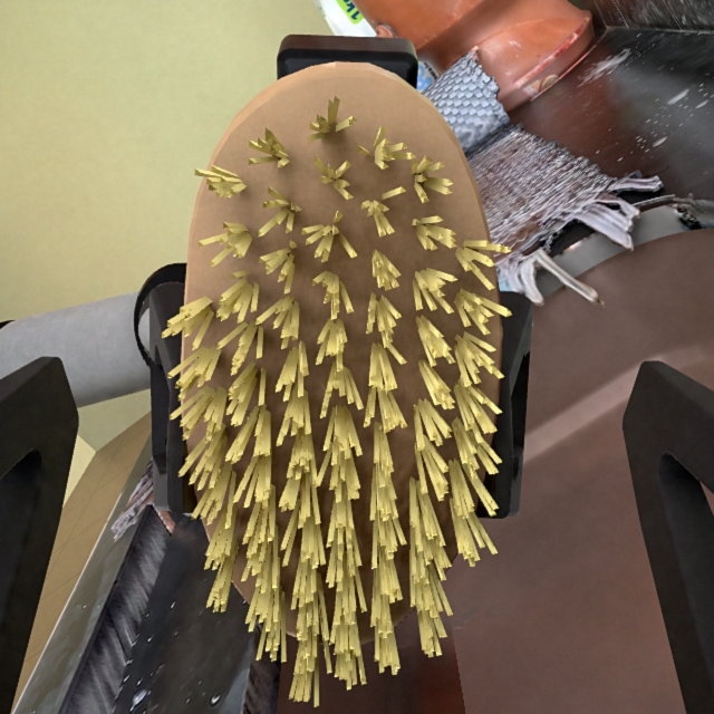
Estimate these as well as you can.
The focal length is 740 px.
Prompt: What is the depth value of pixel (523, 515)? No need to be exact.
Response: Roughly 0.50 meters

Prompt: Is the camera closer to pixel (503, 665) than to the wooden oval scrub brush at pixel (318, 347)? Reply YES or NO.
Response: NO

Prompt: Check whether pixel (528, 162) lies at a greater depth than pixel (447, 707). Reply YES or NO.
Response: YES

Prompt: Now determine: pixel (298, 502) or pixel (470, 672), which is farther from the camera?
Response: Pixel (470, 672)

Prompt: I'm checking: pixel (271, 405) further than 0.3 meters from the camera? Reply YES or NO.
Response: NO

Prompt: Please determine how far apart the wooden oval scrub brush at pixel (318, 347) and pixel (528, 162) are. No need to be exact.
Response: Roughly 0.52 meters

